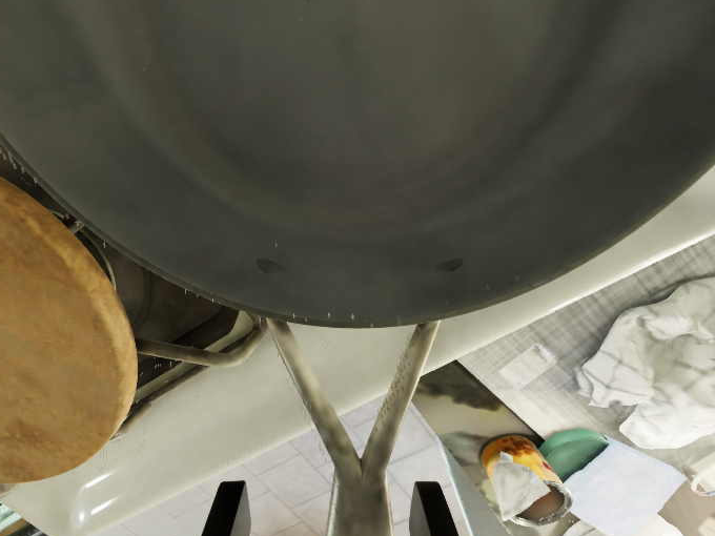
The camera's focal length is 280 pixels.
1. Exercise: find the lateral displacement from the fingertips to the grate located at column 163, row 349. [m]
0.084 m to the left.
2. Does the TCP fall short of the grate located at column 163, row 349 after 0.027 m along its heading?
Yes.
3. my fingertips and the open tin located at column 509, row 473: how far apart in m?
Approx. 0.428 m.
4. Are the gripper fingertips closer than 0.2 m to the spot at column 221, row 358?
Yes.
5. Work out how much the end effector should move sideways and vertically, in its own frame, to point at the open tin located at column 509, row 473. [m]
0.239 m to the right / 0.289 m down.
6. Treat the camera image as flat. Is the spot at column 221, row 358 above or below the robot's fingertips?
Above.
